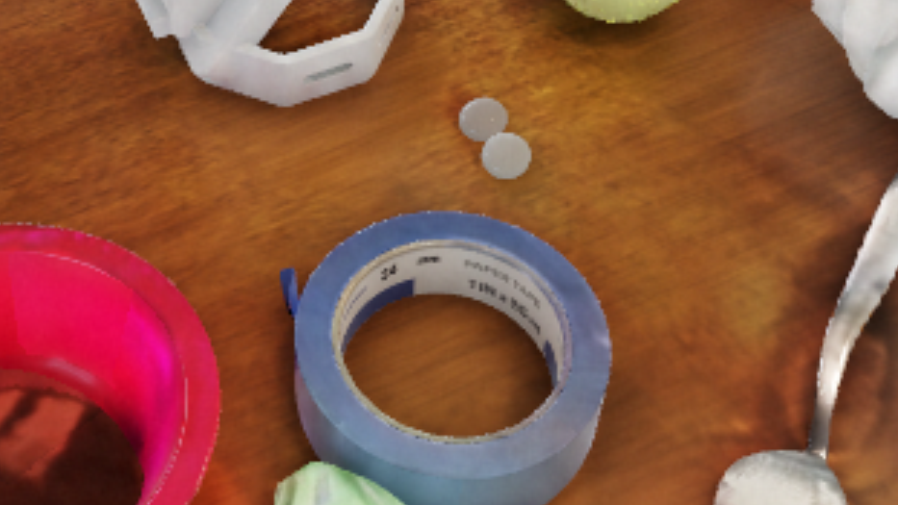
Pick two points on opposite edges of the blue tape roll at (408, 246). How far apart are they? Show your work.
Real size: about 10.8 cm
Edges: (294, 391), (611, 349)
Apparent size = sqrt((611 - 294)^2 + (391 - 349)^2) = 320 px
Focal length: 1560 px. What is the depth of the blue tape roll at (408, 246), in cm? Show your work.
Depth = focal length * real size / apparent size = 1560 * 10.8 / 320 = 52.6 cm
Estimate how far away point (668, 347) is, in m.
0.567
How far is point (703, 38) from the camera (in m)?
0.643
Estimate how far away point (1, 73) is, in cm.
64.4
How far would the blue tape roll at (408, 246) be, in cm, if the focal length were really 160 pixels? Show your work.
Depth = focal length * real size / apparent size = 160 * 10.8 / 320 = 5.4 cm
